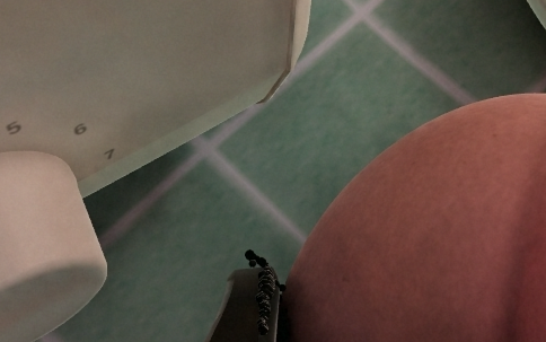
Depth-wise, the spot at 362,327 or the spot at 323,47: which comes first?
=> spot at 362,327
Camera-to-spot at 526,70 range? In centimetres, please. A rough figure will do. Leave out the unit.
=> 18
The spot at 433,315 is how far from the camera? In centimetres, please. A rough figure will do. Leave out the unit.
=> 9
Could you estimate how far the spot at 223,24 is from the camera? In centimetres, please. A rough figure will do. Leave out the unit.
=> 11
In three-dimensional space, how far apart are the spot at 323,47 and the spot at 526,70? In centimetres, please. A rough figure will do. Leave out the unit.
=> 4
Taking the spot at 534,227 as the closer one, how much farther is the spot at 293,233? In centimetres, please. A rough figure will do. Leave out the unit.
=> 8
